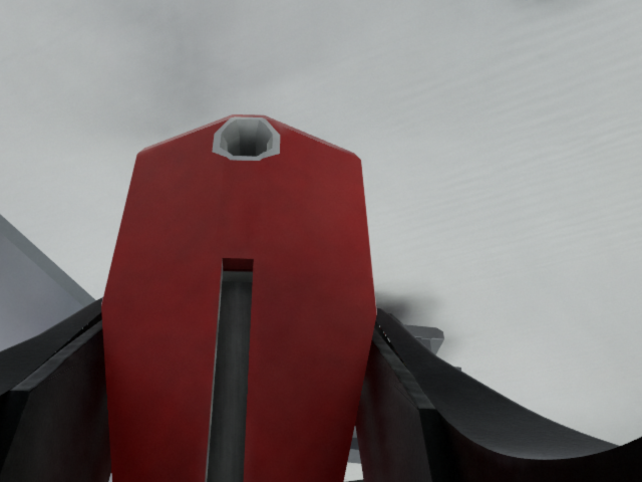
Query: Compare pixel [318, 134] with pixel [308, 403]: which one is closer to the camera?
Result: Pixel [308, 403]
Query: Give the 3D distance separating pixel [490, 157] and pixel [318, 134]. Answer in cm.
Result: 5.9 centimetres
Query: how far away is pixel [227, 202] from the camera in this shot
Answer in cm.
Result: 12.0 centimetres
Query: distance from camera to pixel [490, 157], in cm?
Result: 22.6 centimetres
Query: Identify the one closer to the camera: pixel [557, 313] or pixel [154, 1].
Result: Pixel [154, 1]
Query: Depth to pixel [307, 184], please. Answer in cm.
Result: 13.1 centimetres
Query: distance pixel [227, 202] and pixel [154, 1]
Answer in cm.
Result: 9.1 centimetres
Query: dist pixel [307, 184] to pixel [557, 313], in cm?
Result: 19.8 centimetres
